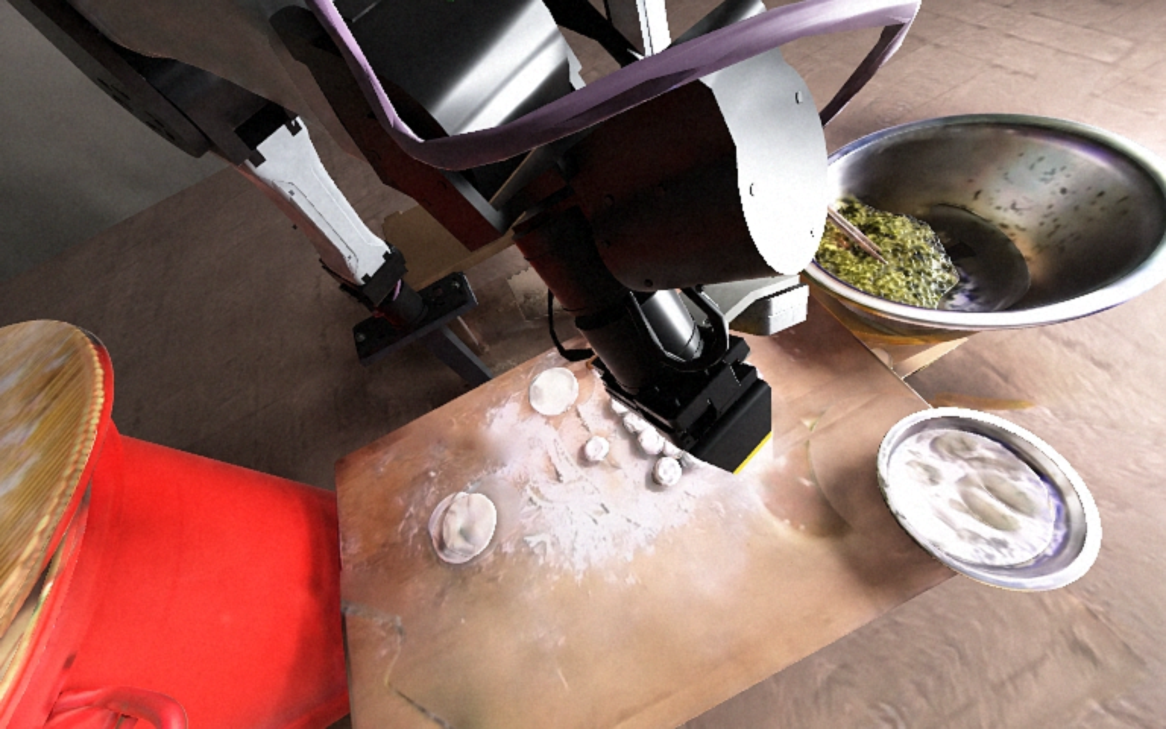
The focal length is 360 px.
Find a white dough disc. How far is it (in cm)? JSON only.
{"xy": [557, 394], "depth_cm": 48.3}
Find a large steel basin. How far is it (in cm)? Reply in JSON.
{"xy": [1095, 195], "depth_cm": 39.0}
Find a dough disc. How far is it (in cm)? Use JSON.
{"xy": [463, 533], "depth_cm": 41.9}
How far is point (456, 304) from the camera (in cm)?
57.7
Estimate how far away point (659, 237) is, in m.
0.11
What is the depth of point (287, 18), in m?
0.11
